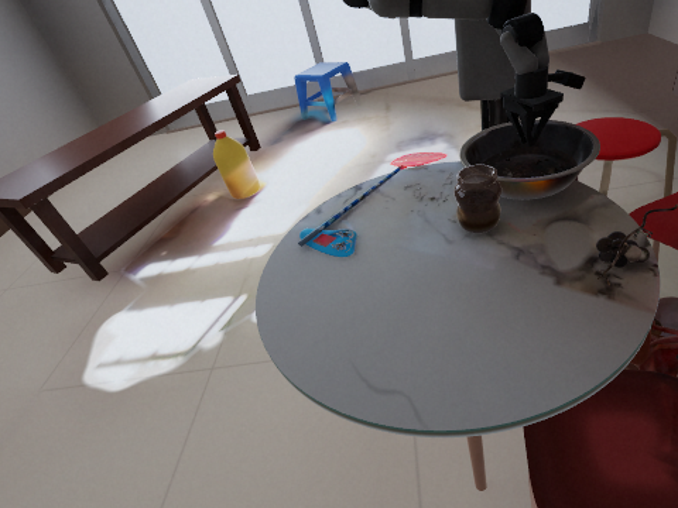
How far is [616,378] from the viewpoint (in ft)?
2.065

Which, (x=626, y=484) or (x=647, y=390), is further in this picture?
(x=647, y=390)

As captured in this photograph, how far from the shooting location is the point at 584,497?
51.9 cm

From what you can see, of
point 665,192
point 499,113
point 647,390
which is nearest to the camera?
point 647,390

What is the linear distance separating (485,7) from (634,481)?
77.4 centimetres

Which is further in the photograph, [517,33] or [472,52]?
[472,52]

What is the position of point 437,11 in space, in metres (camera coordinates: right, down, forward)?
(0.180, -0.439, 0.725)

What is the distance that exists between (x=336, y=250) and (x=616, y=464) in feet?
1.867

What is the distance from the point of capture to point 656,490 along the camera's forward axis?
1.635ft

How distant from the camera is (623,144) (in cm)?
109.1

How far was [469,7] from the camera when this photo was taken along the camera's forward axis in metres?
0.703

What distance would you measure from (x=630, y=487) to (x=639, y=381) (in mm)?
178

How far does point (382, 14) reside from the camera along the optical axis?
0.759 m

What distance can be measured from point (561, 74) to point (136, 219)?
6.306ft

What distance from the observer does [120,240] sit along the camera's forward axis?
1934mm

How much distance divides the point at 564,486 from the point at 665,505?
0.118 meters

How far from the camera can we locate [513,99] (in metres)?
0.734

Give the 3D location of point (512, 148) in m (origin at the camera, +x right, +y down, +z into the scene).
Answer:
(0.412, -0.250, 0.931)

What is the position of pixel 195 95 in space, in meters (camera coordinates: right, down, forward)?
(-0.742, -0.841, 2.233)

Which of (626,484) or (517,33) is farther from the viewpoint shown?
(517,33)

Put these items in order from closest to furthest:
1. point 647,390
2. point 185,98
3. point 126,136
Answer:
1. point 647,390
2. point 126,136
3. point 185,98

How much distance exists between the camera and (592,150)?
29.51 inches

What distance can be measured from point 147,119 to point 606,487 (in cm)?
221.9
